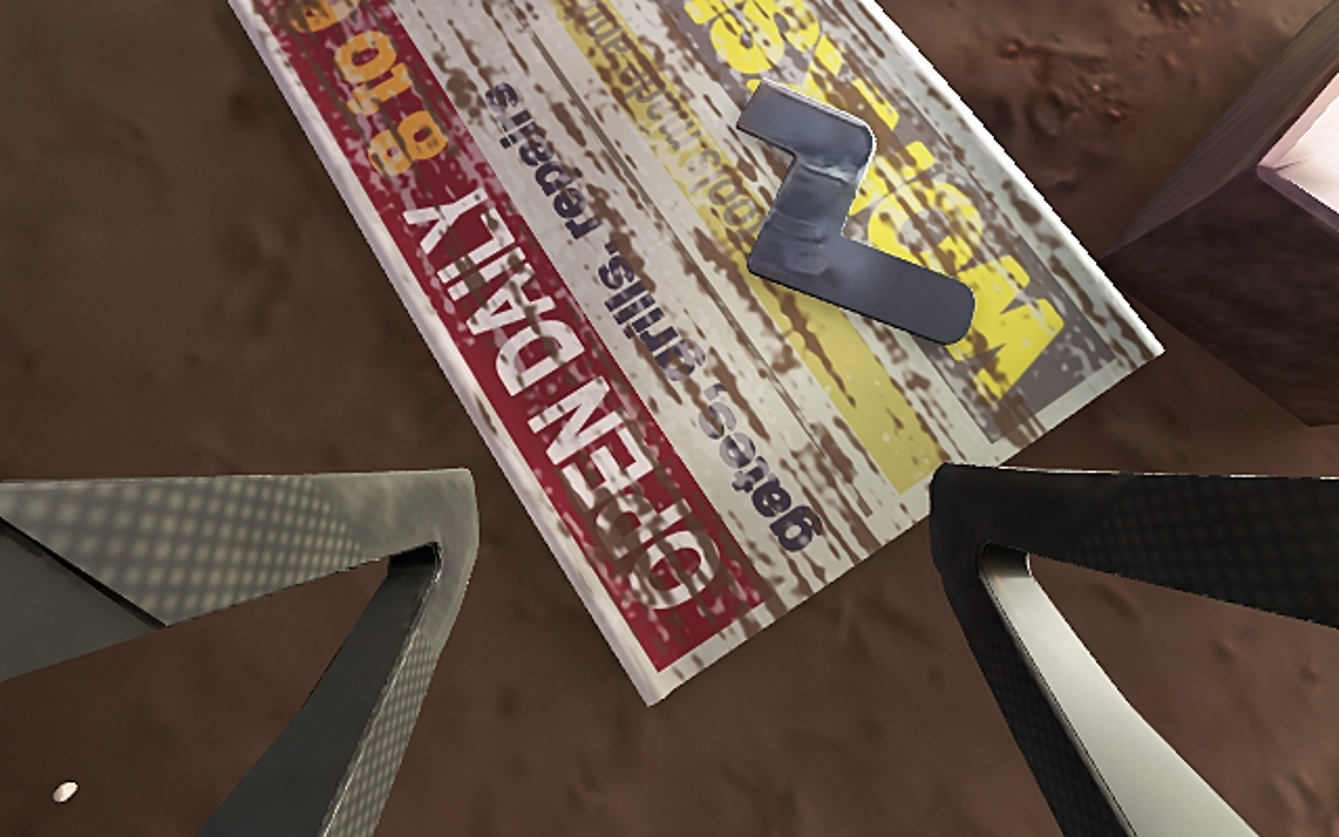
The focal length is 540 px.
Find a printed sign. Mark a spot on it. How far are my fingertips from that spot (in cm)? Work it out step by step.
Where the fingertips would meet: at (703, 502), depth ≈ 8.6 cm
Printed sign: at (683, 530), depth ≈ 24.4 cm
Forward = object depth - fingertip depth = 24.4 - 8.6 = 15.8 cm
Right of the fingertips ≈ 0.1 cm
Down from the fingertips ≈ 3.7 cm
Straight-line distance = sqrt(forward^2 + right^2 + down^2) = sqrt(15.8^2 + 0.1^2 + 3.7^2) = 16.2 cm
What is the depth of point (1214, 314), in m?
0.248
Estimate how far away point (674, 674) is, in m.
0.232
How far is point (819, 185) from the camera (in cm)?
27.3
